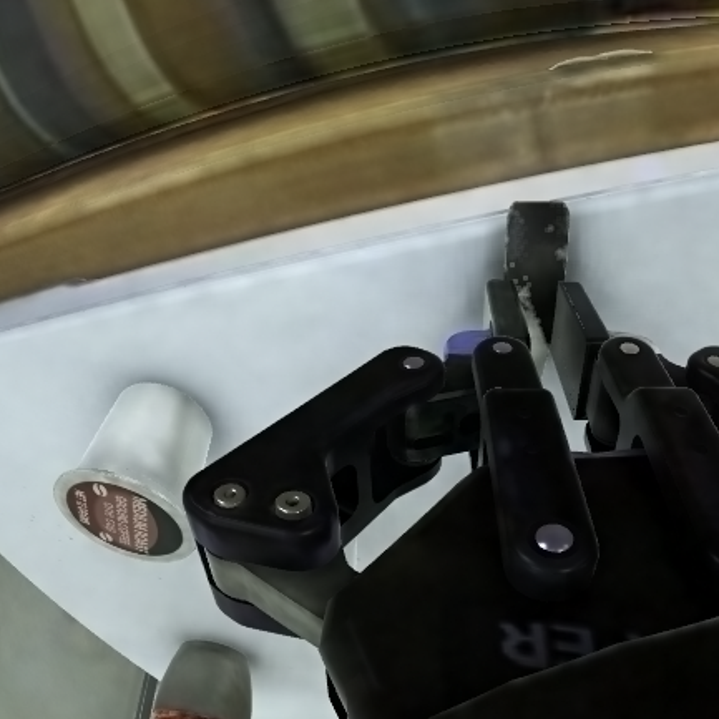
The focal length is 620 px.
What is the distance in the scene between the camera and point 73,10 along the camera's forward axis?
166 millimetres

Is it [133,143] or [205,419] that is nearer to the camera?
[205,419]

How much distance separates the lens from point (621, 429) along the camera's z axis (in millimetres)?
105

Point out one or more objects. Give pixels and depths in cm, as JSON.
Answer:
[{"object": "coffee pod", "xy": [135, 474], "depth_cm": 17.5}, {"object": "potted succulent", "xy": [196, 693], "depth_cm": 32.3}]

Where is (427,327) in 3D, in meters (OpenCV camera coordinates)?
(0.020, -0.009, 0.180)

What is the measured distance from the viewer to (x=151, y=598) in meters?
0.326

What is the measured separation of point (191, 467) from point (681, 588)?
158mm

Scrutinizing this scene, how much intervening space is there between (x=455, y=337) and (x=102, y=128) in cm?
15.8

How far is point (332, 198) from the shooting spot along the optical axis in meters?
0.194

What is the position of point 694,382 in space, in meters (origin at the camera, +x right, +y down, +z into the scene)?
(0.068, 0.006, 0.113)

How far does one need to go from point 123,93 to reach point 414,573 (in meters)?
0.189

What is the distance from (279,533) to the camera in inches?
3.24

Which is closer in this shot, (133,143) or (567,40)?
(567,40)

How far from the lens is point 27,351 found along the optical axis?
0.206 meters

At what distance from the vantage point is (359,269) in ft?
0.556

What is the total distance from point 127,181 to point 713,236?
19.2 centimetres

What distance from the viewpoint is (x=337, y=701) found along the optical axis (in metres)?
0.076

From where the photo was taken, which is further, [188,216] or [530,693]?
[188,216]
